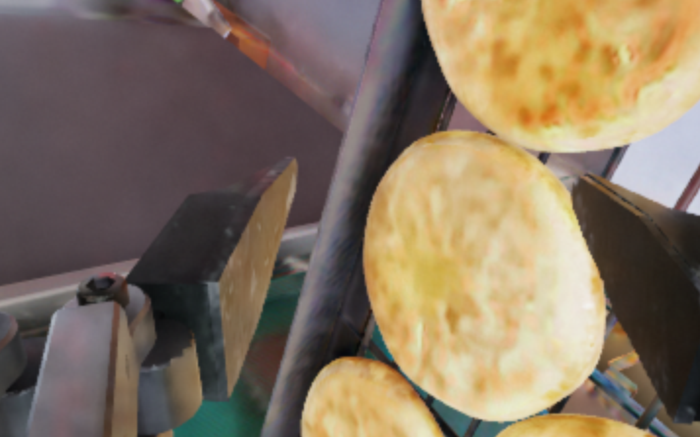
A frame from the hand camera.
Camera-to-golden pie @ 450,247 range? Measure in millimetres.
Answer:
About 230mm from the camera.
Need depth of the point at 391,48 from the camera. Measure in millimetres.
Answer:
The camera is 252mm from the point at 391,48.
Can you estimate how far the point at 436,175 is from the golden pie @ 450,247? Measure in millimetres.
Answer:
roughly 29mm
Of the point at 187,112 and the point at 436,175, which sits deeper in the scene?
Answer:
That would be the point at 187,112.
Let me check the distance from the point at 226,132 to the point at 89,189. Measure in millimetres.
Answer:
Estimated: 263mm.
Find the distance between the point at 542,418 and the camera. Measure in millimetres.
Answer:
Roughly 224mm from the viewpoint.
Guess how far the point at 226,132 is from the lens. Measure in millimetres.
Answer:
I'd estimate 932mm.
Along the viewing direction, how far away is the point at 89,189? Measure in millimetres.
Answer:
About 718mm from the camera.
